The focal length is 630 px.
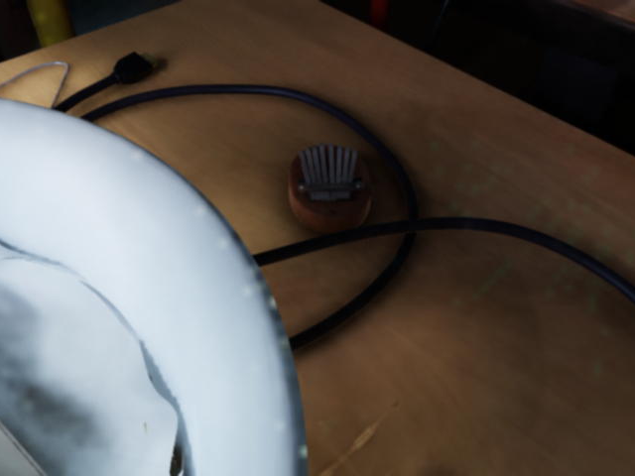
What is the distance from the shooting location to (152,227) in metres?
0.17

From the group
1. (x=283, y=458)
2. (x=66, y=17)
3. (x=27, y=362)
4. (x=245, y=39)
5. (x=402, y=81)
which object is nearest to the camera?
(x=283, y=458)

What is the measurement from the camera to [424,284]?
36.1 cm

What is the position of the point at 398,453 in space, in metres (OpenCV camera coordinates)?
(0.037, 0.098, 0.289)

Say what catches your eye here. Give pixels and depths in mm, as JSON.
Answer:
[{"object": "black cable", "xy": [506, 227], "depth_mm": 352}]

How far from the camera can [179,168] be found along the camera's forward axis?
0.43 meters

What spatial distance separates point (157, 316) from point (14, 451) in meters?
0.06

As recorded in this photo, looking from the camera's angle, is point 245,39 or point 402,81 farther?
point 245,39

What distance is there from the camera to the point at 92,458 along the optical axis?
0.615 ft

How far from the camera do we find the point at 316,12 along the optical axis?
23.57 inches

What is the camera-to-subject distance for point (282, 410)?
12.8 cm

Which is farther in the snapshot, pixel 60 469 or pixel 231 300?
pixel 60 469

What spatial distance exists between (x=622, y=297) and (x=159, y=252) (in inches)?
11.35

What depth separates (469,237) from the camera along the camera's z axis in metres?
0.39

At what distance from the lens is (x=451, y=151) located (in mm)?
451

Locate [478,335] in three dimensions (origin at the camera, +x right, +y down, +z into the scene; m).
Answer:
(0.086, 0.052, 0.337)

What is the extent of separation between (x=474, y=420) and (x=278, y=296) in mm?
122

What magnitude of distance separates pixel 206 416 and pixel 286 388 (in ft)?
0.06
